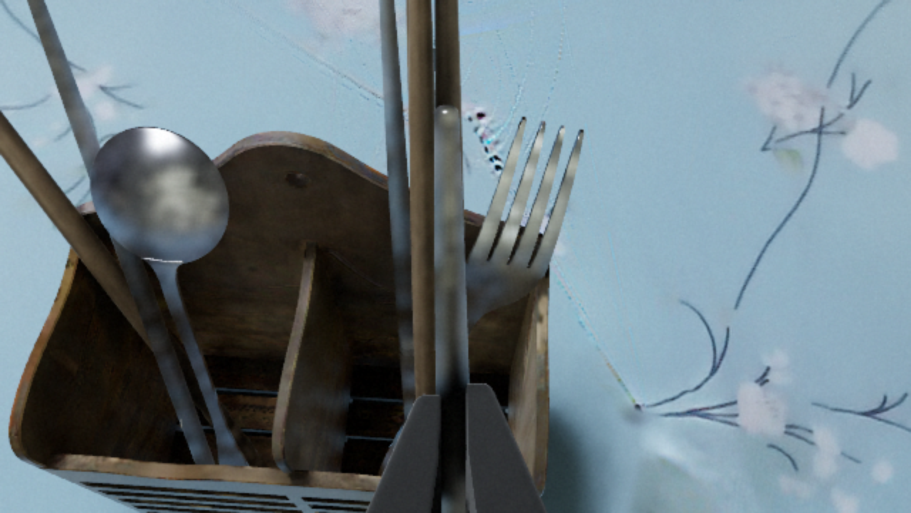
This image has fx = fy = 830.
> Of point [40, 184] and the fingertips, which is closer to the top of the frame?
Point [40, 184] is nearer the top of the frame than the fingertips.
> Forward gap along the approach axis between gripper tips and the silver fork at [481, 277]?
Approx. 4.3 inches.
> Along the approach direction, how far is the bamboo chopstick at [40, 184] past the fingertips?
Looks like 4.4 inches.
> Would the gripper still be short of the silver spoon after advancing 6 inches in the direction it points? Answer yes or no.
no
